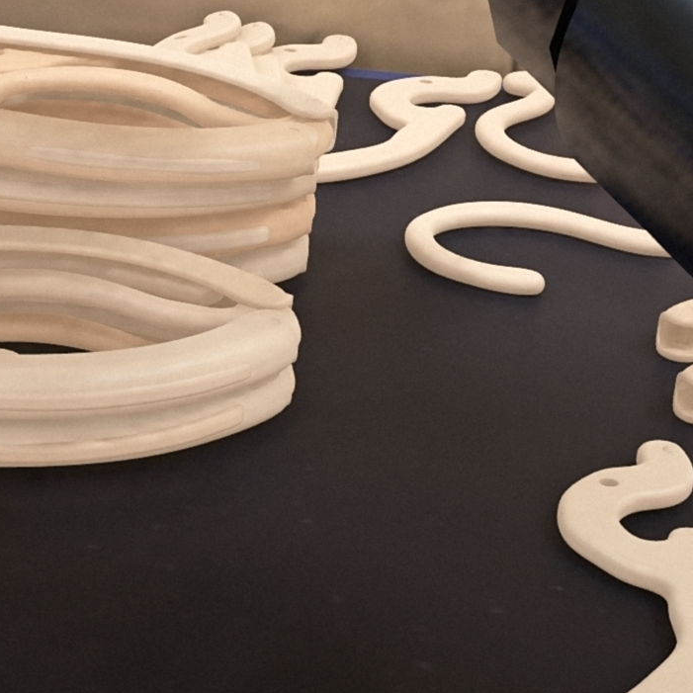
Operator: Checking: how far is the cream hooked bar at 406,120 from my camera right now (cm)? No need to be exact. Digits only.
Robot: 68
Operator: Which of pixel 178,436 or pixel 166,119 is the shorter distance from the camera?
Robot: pixel 178,436
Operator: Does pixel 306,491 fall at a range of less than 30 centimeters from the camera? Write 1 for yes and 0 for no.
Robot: 0
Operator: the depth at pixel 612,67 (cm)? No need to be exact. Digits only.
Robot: 36
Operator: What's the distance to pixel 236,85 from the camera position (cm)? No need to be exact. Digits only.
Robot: 58
